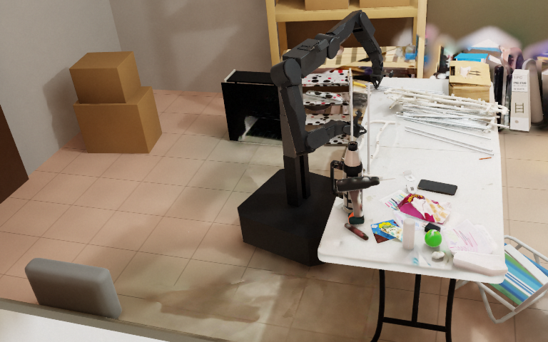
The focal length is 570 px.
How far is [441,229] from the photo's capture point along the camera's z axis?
2421 mm

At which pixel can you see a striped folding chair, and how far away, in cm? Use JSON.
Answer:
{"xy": [519, 282], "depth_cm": 280.0}

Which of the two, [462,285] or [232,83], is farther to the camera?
[232,83]

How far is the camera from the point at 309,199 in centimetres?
351.4

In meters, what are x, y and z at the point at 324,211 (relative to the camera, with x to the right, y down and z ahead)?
(0.300, 0.245, 3.390)

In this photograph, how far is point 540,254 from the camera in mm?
2966

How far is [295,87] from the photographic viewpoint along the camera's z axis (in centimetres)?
279.1

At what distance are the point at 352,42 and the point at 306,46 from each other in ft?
6.230

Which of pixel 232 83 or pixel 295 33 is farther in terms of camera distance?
pixel 295 33

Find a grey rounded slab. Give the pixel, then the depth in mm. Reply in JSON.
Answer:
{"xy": [102, 274], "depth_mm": 2967}

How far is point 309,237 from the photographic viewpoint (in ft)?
10.505

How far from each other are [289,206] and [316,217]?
20.1 centimetres

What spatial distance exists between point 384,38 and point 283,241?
2.187m

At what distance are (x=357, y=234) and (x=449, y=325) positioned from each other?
58.3 cm

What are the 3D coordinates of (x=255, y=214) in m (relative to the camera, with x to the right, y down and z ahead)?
(-0.110, 0.265, 3.427)

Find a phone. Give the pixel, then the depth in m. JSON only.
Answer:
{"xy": [450, 188], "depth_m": 2.644}

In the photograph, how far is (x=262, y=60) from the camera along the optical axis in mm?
5229

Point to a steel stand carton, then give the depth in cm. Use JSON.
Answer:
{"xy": [523, 117], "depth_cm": 434.7}

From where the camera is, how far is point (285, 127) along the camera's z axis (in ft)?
10.457

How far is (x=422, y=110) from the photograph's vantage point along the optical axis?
329.2 cm
